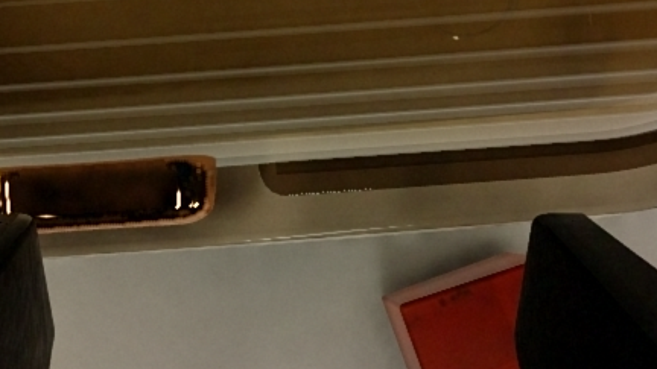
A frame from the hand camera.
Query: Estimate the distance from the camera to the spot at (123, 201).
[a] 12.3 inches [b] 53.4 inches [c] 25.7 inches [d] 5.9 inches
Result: [d]
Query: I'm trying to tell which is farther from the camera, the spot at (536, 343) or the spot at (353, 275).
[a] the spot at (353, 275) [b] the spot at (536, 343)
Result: [a]
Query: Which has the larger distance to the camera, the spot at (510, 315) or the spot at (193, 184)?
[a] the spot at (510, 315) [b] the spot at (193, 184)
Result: [a]
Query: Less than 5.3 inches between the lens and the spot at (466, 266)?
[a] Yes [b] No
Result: [b]
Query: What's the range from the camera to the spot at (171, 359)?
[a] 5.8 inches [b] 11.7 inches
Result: [b]
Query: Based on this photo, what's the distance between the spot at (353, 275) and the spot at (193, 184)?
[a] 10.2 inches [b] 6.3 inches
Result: [b]
